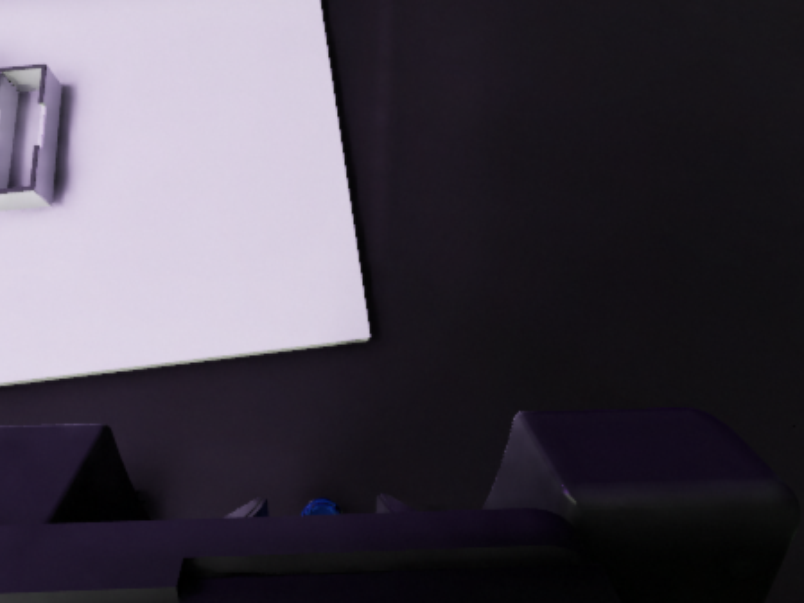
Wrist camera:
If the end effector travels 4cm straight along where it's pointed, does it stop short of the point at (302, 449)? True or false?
False

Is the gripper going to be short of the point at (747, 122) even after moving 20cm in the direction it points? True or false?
False

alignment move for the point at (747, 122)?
Shift it 17.9cm right and 8.3cm up.

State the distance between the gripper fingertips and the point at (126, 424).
Approximately 7.1cm.

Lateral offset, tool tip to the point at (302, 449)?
Around 0.6cm left.

